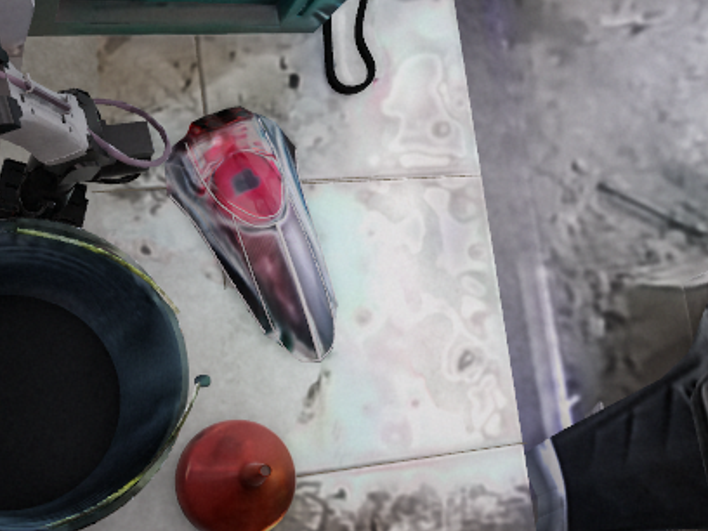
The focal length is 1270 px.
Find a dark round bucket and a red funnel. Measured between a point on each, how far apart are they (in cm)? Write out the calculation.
Dark round bucket: at (23, 347), depth ≈ 151.7 cm
Red funnel: at (235, 455), depth ≈ 156.5 cm
Gap in the image plane ≈ 28.3 cm
Depth gap = 156.5 - 151.7 = 4.8 cm
Total distance = sqrt(gap in the image plane^2 + depth gap^2) = sqrt(28.3^2 + 4.8^2) = 28.7 cm
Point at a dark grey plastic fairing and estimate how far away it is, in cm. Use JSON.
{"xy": [694, 415], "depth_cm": 171.9}
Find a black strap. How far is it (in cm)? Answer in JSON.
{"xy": [370, 77], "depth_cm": 183.8}
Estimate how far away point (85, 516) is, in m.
1.31
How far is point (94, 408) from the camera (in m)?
1.53
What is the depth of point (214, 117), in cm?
171.3
